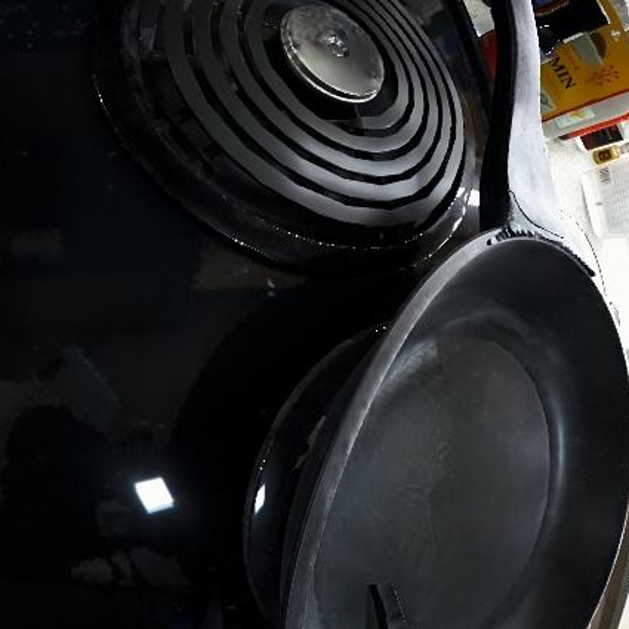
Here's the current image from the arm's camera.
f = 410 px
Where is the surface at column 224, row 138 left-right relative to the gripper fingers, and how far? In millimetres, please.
26 millimetres left
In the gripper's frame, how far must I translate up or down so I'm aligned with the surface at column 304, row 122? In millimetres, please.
177 millimetres up
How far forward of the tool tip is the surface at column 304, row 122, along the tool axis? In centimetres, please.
roughly 2.9 centimetres
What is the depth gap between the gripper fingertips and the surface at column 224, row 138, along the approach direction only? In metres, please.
roughly 0.011 metres
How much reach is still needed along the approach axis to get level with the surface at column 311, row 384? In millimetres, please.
roughly 43 millimetres
